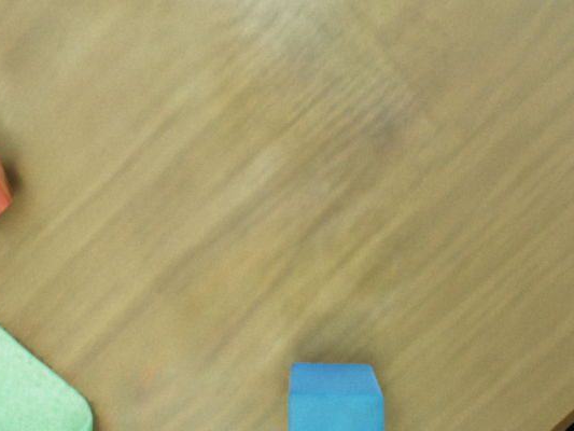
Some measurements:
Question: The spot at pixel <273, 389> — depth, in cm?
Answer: Maybe 20.2 cm.

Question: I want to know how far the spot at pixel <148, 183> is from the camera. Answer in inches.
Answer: Roughly 7.8 in from the viewpoint.

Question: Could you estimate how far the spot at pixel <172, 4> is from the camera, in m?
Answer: It's about 0.195 m away.

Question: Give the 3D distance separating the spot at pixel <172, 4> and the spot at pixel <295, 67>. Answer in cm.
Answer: I'd say 5.0 cm.

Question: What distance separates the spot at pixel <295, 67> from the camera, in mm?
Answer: Around 195 mm.

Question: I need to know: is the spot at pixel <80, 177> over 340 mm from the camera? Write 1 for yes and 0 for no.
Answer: 0

